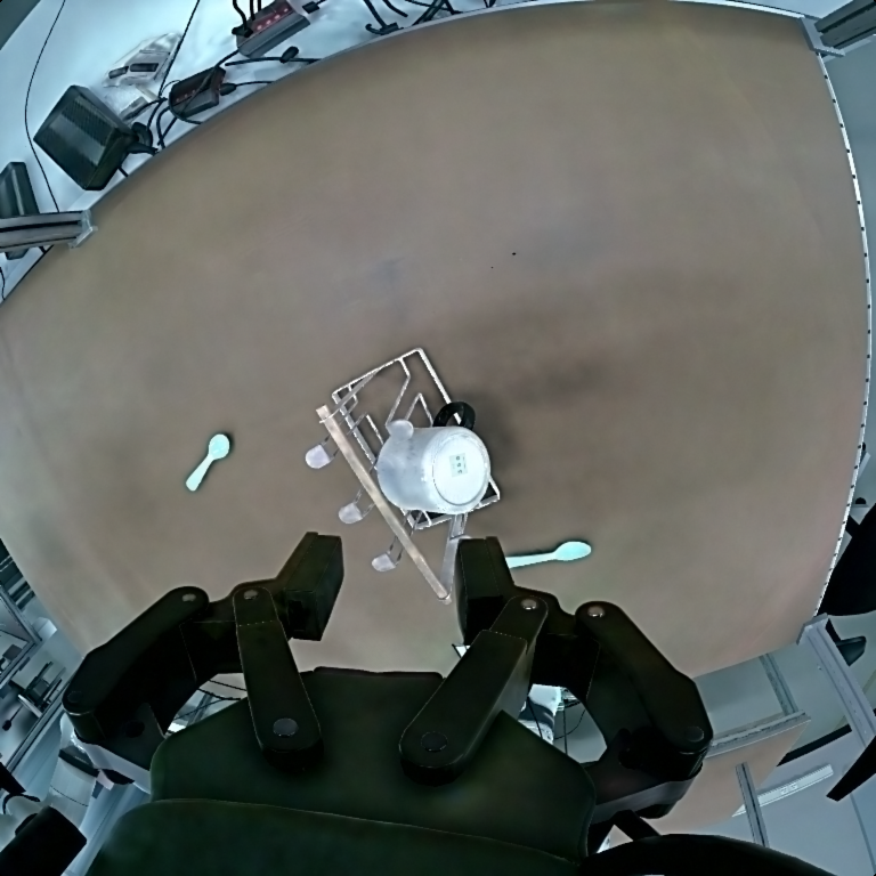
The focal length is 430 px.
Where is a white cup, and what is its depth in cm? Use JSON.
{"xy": [449, 459], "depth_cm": 40.8}
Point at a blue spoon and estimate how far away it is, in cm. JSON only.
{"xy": [574, 551], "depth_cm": 59.4}
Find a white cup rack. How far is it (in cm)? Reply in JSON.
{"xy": [406, 431], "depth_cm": 38.1}
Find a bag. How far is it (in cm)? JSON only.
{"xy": [155, 63], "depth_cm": 36.6}
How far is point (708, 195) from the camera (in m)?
0.382
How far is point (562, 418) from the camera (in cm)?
52.1
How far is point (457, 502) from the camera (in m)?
0.412
